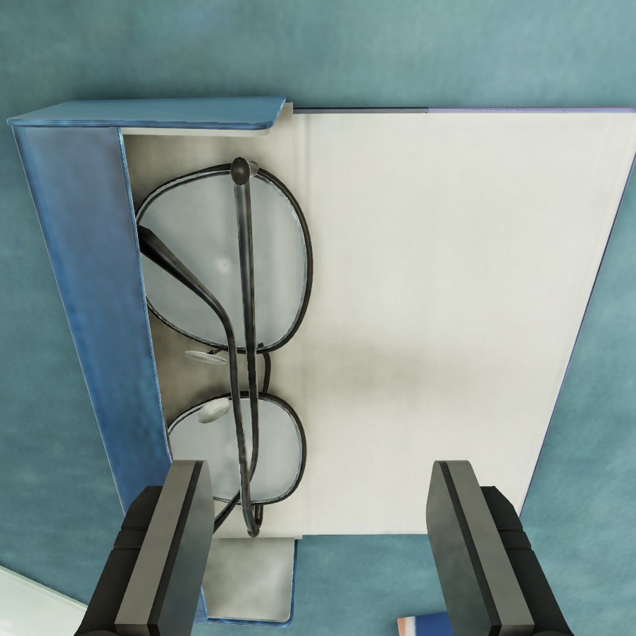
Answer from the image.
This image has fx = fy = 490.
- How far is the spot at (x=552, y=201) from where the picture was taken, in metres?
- 0.132 metres
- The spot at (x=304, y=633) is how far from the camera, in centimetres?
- 23.9 centimetres
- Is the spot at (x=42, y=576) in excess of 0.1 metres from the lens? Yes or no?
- yes
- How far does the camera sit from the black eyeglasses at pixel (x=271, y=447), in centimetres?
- 17.3 centimetres
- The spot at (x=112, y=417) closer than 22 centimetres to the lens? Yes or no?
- yes
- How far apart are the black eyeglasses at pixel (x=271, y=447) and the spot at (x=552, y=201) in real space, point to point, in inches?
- 4.6 inches
